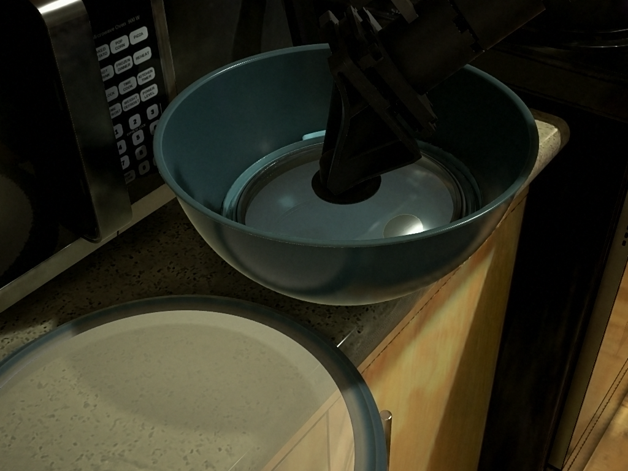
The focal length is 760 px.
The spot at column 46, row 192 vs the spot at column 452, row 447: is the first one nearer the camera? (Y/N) Y
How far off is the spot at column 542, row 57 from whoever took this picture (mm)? 813
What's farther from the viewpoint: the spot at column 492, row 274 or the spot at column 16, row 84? spot at column 492, row 274
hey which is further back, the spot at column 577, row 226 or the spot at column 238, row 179 spot at column 577, row 226
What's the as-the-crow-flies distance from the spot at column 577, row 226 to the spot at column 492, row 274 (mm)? 114
